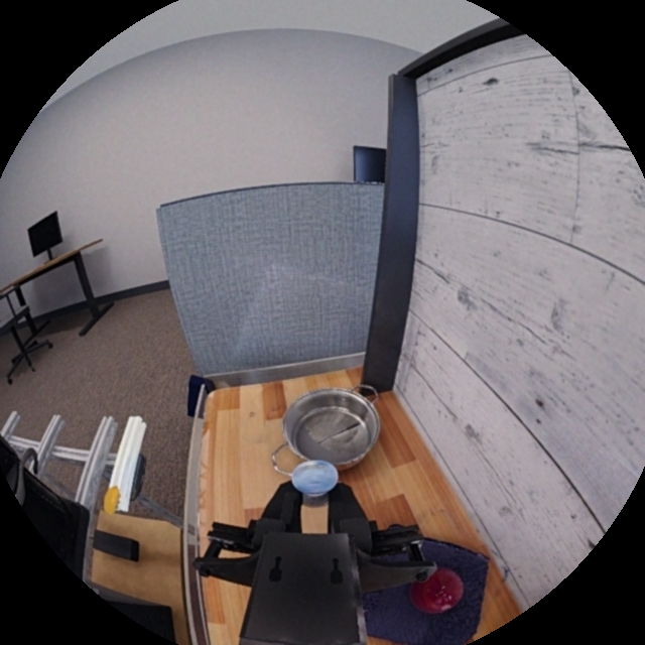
(1) Kindly provide the distance between the metal pot at [321, 425] and the point at [340, 513]. (Unit: m) Leave out the unit.
Solution: 0.174
(2) what is distance of the metal pot at [321, 425] to the camera
(Unit: m) Leave out the unit.
Solution: 0.259
(3) From the blue handled utensil at [314, 483], how far is the point at [394, 525], in m? Leave out the unit.
Solution: 0.129
